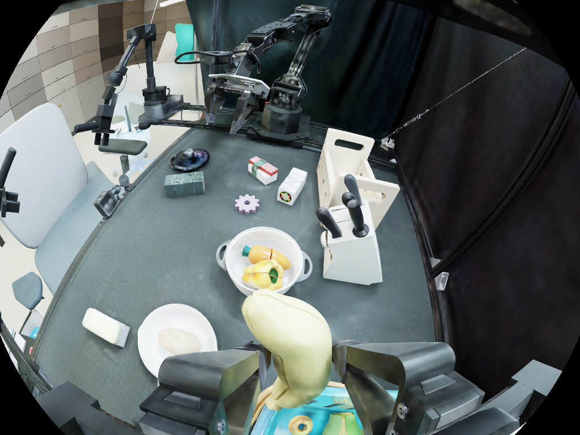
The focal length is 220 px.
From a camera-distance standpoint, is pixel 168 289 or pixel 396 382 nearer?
pixel 396 382

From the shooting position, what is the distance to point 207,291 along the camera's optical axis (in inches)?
12.52

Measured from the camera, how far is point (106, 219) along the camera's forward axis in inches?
14.44

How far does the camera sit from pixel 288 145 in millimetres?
666

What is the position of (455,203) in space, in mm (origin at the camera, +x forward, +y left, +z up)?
(373, -359, 31)

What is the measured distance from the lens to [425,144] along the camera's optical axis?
52.6 centimetres

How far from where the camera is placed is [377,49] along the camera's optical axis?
1.763ft

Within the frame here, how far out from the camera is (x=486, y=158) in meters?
0.28

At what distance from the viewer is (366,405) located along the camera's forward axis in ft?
0.20

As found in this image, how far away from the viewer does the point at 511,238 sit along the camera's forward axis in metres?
0.21

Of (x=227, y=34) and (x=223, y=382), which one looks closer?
(x=223, y=382)

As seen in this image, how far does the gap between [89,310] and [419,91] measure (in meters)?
1.02

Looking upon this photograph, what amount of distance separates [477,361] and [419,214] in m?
0.39

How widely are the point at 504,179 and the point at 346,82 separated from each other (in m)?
0.62

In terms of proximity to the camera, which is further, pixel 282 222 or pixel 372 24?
pixel 372 24

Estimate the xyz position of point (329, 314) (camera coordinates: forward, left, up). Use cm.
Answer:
(32.3, -6.5, -15.8)

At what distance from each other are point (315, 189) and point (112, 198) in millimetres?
491
